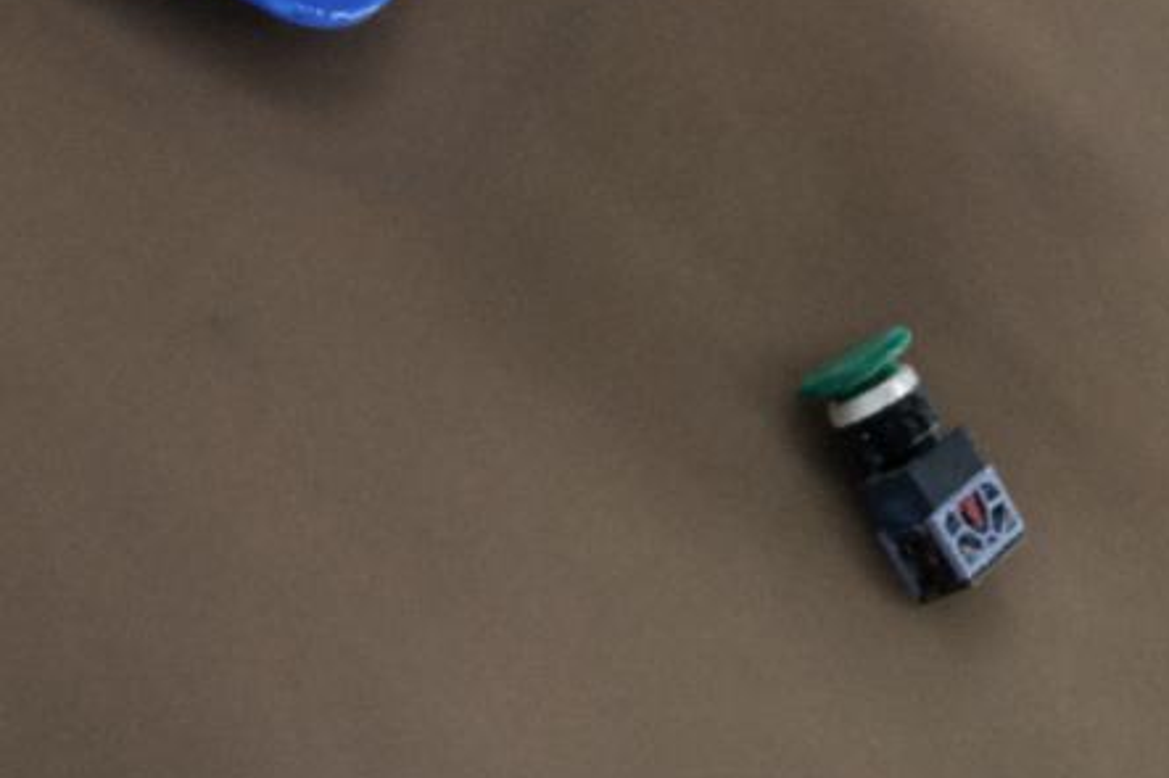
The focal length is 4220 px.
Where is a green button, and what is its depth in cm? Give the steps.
Location: (916, 491)
Edges: (848, 348), (978, 579)
Size in pixels = sqrt((978 - 848)**2 + (579 - 348)**2) = 265 px
Actual size ~ 8.2 cm
Distance from the camera = focal length * actual size / size in pixels = 4220 * 8.2 / 265 = 130.6 cm
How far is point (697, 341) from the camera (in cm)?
129.2
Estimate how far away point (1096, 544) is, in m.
1.36
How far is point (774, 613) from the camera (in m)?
1.27
